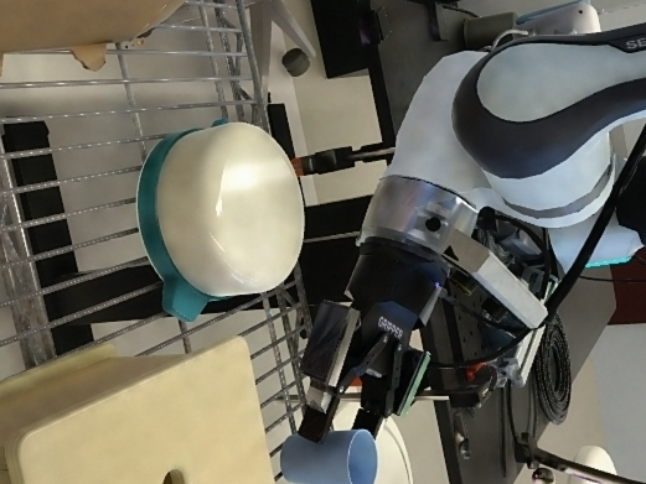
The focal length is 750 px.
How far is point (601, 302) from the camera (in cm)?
152.7
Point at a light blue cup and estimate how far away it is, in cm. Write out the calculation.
Position in the image: (352, 456)
Edge pixels: (280, 462), (378, 462)
Span in pixels = 378 - 280 = 98 px
Physical span: about 7.8 cm
Distance = focal length * physical span / span in pixels = 750 * 7.8 / 98 = 59.7 cm
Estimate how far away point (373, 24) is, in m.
0.761
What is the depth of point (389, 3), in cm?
80.7
